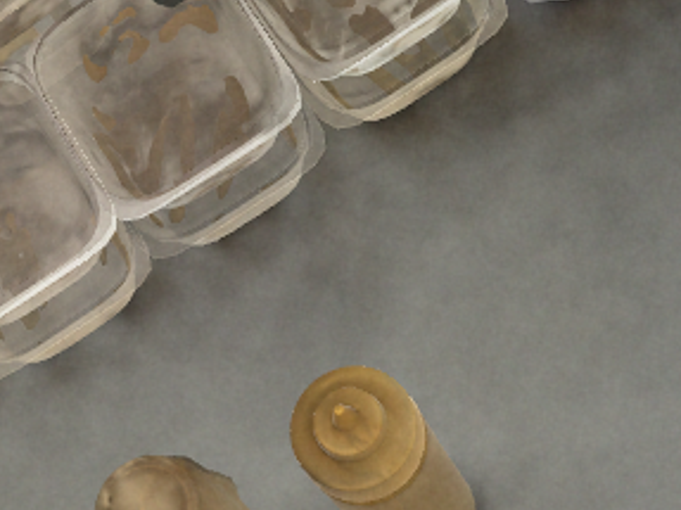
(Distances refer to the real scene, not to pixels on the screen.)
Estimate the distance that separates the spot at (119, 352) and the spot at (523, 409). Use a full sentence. The 3D distance between the spot at (119, 352) and the spot at (523, 409) comes to 22.6 cm.
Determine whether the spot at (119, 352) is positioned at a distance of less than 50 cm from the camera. no
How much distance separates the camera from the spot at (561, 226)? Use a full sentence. The spot at (561, 226) appears at a camera distance of 110.8 cm.
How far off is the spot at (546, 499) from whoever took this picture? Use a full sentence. The spot at (546, 499) is at a depth of 106.0 cm.
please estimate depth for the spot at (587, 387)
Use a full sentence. The spot at (587, 387) has a depth from the camera of 107.6 cm.
